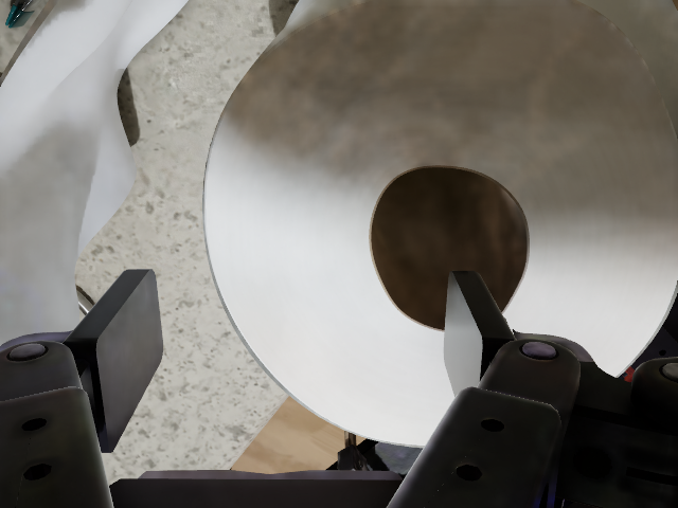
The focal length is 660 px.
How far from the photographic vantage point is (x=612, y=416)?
91mm

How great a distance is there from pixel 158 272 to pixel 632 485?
0.421 metres

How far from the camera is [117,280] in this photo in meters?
0.131

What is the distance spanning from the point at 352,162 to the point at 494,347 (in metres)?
0.060

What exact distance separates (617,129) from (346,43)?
6.6cm

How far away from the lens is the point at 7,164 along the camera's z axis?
22.3 centimetres

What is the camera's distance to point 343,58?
0.138m

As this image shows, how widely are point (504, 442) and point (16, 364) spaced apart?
2.70 inches

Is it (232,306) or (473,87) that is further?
(232,306)

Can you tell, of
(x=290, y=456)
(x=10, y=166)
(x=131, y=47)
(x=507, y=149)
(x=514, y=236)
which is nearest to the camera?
(x=507, y=149)

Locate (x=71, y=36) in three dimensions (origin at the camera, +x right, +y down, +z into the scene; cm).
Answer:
(-7.6, -6.2, 18.7)

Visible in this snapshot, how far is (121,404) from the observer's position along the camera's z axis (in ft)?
0.388

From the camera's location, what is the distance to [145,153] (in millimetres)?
438

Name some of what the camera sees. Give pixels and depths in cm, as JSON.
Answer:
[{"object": "small clip", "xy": [17, 16], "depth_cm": 38.4}]

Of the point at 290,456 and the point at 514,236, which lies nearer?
the point at 514,236

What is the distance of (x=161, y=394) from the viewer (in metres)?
0.522

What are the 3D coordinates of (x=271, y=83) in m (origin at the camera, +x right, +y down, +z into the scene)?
(-0.014, -0.037, 0.141)

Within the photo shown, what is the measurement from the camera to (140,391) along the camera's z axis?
13.0cm
